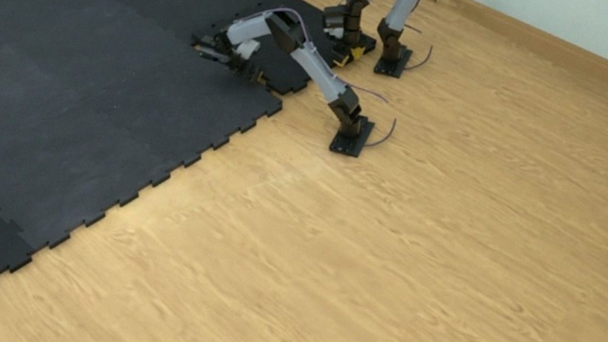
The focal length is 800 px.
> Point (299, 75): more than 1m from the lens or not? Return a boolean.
true
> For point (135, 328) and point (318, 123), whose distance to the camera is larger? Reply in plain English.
In this photo, of point (135, 328) and point (318, 123), the more distant one is point (318, 123).
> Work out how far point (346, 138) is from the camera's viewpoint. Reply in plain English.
Looking through the camera, point (346, 138) is about 2.50m away.
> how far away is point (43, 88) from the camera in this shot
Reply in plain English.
From the viewpoint of this photo, point (43, 88) is 2.66m away.
